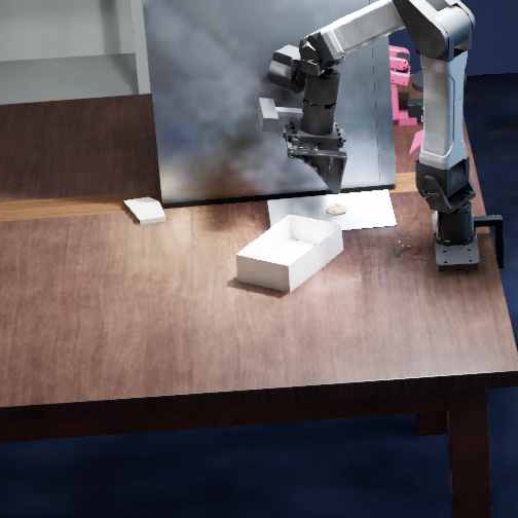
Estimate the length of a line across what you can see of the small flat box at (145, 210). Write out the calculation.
Physical span ≈ 5.5 cm
Edges: (130, 213), (162, 208)
Span in pixels = √((162 - 130)² + (213 - 208)²) = 32 px
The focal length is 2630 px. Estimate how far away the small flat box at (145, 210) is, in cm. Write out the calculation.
Distance = focal length · physical span / span in pixels = 2630 · 5.5 / 32 = 452.0 cm
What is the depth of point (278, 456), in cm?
523.8
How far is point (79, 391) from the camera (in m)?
4.018
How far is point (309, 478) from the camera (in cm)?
515.3
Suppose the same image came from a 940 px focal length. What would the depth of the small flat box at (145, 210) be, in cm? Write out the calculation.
Distance = focal length · physical span / span in pixels = 940 · 5.5 / 32 = 161.6 cm
